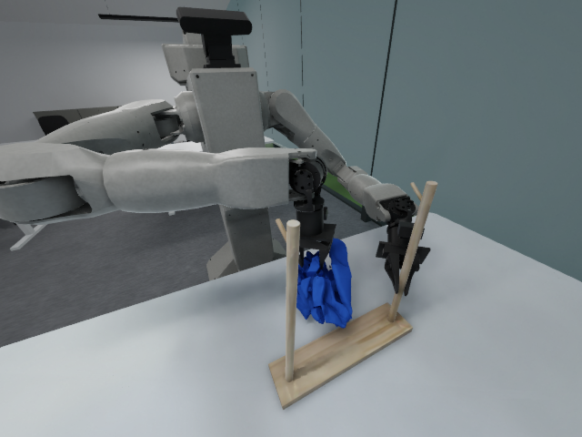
**Question:** What distance separates the spot at column 277, row 184 from the camera?
A: 21 inches
B: 9 inches
C: 33 inches
D: 14 inches
**Answer:** D: 14 inches

**Question:** need distance the spot at column 406, row 318 to the wooden rack at column 387, row 323
A: 14 inches
B: 3 inches
C: 5 inches
D: 8 inches
**Answer:** B: 3 inches

**Question:** Please report the distance between the lens and the spot at column 202, row 366.
A: 10 inches
B: 18 inches
**Answer:** B: 18 inches

**Question:** What distance separates the spot at column 406, row 318 from the camera?
A: 38 inches
B: 125 inches
C: 69 inches
D: 21 inches
**Answer:** D: 21 inches

**Question:** Camera-wise, the spot at column 227, row 14 or the spot at column 329, row 147, which is closer?
A: the spot at column 329, row 147
B: the spot at column 227, row 14
**Answer:** B: the spot at column 227, row 14

**Question:** Estimate the true distance between the spot at column 185, row 415 and the spot at column 405, row 351.
A: 18 inches
B: 28 inches
**Answer:** A: 18 inches

